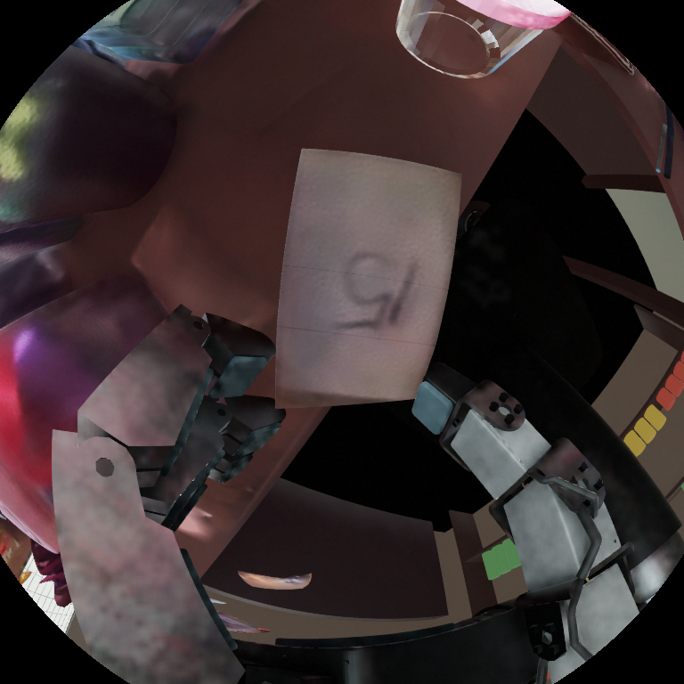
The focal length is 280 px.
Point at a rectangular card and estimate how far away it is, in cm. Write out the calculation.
Position in the image: (347, 342)
Endpoints: (281, 276), (447, 297)
Size in the image = √((447 - 281)² + (297 - 276)²) = 167 px
True size ≈ 6.3 cm
Depth = focal length · true size / size in the image = 280 · 6.3 / 167 = 10.6 cm
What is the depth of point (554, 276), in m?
0.496
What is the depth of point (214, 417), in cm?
10.0
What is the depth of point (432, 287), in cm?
10.0
